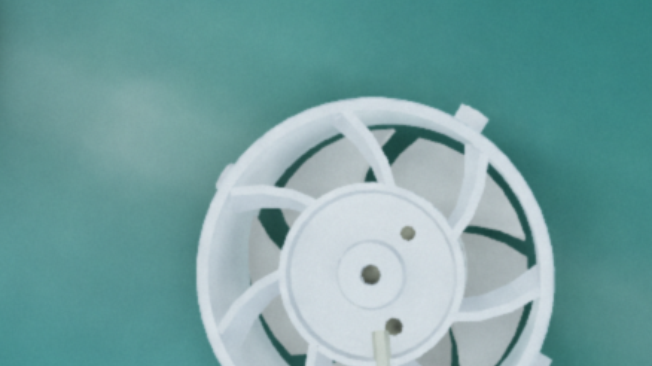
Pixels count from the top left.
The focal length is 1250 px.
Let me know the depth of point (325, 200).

About 177 millimeters from the camera.

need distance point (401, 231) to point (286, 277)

Close to 17 millimeters.

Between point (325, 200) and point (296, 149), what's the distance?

26 millimeters

